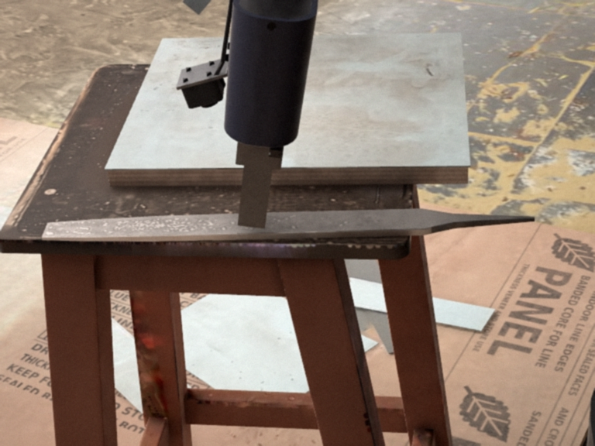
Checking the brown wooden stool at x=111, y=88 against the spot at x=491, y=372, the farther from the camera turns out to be the spot at x=491, y=372.
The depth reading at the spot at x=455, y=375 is 145 centimeters.
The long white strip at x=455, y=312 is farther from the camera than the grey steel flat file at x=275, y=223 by 70 centimeters.
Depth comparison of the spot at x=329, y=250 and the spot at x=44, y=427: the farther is the spot at x=44, y=427.
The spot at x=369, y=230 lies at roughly 84 centimeters from the camera.
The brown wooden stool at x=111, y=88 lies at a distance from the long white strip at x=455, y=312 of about 65 centimeters.
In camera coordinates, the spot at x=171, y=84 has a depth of 103 centimeters.
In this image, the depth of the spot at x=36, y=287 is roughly 166 centimeters.
